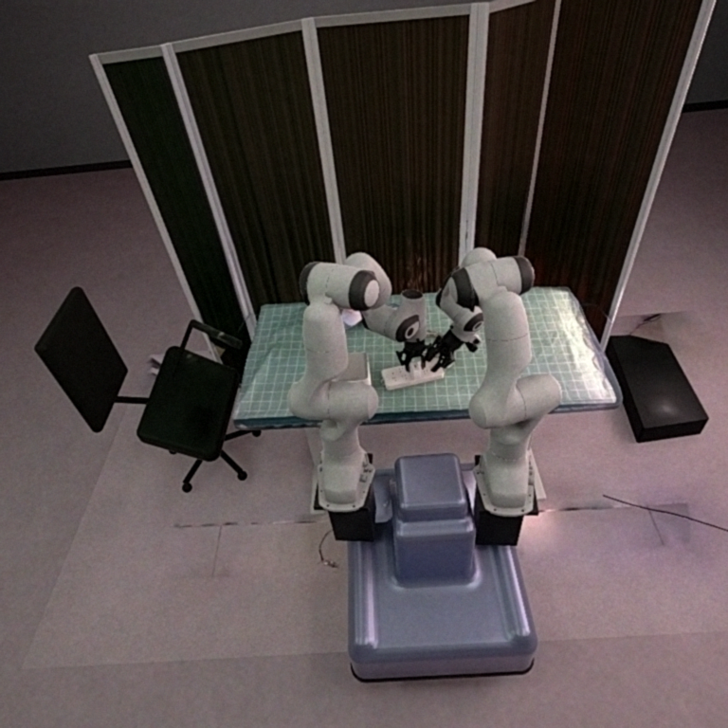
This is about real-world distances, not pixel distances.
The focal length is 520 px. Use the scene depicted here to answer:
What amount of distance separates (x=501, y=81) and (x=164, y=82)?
1263 millimetres

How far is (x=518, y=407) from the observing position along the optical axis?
1346 mm

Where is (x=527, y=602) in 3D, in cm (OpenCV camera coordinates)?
(53.5, 78.0, 170.6)

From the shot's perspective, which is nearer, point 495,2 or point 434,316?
point 495,2

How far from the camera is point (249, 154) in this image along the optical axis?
6.980 feet

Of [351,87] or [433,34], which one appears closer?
[433,34]

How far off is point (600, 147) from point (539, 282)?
750mm

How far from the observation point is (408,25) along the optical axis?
1881 millimetres

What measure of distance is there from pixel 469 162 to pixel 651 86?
0.727m

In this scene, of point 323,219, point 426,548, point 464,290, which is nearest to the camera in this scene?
point 464,290

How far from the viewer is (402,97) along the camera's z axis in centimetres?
205.2

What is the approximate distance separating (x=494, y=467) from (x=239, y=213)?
1.524m

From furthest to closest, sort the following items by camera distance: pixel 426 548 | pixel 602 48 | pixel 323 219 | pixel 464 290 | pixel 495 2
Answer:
pixel 323 219, pixel 602 48, pixel 495 2, pixel 426 548, pixel 464 290

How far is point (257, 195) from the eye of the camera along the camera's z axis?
7.371 feet

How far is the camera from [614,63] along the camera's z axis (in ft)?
6.618

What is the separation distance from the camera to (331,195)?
234.9 centimetres

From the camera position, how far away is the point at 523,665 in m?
1.698

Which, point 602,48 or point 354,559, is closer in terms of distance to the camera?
point 354,559

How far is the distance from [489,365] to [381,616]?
3.065 ft

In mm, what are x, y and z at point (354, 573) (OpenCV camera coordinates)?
(-31, 722, 1803)

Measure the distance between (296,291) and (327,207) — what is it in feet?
1.511

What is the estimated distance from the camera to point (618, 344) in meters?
2.853

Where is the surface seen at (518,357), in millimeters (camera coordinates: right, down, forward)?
(385, -15, 1303)
